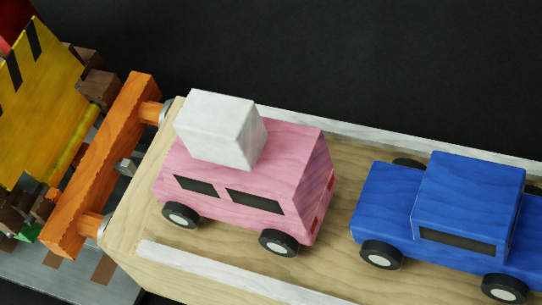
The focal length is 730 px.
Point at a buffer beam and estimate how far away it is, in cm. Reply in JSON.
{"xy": [86, 207], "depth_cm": 31.6}
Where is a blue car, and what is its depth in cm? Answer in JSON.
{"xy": [472, 237], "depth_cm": 22.2}
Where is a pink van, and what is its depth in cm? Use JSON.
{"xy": [277, 186], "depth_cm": 23.8}
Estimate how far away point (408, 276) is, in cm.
25.5
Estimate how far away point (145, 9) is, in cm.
43.8
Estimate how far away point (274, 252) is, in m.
0.270
